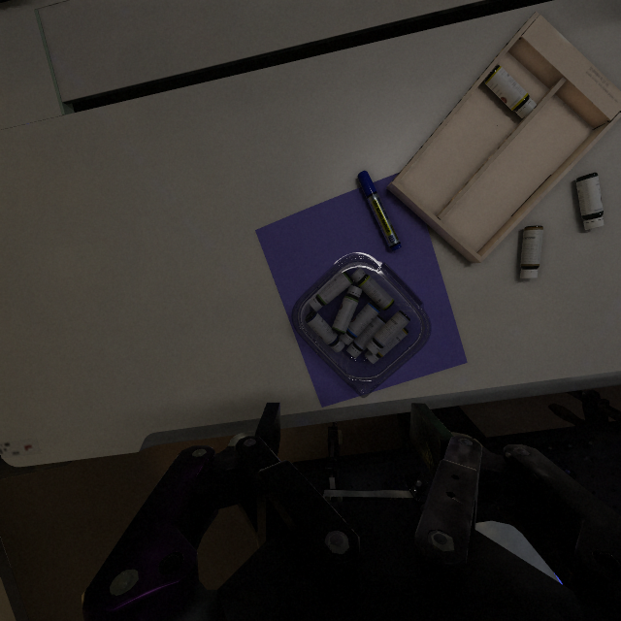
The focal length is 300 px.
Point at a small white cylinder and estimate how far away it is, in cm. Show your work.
Pixel: (509, 95)
Opposite edges: (491, 72), (522, 104)
Size in pixels = sqrt((522 - 491)^2 + (104 - 72)^2) = 45 px
Actual size ≈ 6.3 cm
Depth = focal length * actual size / size in pixels = 300 * 6.3 / 45 = 42.0 cm
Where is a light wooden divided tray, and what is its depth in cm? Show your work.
Pixel: (464, 157)
Opposite edges: (461, 99), (556, 184)
Size in pixels = sqrt((556 - 461)^2 + (184 - 99)^2) = 127 px
Actual size ≈ 18.5 cm
Depth = focal length * actual size / size in pixels = 300 * 18.5 / 127 = 43.7 cm
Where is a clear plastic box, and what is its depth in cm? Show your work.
Pixel: (380, 325)
Opposite edges: (321, 276), (405, 363)
Size in pixels = sqrt((405 - 321)^2 + (363 - 276)^2) = 121 px
Actual size ≈ 18.0 cm
Depth = focal length * actual size / size in pixels = 300 * 18.0 / 121 = 44.6 cm
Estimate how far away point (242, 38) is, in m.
0.462
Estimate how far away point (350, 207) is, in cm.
48.6
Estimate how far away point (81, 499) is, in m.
1.451
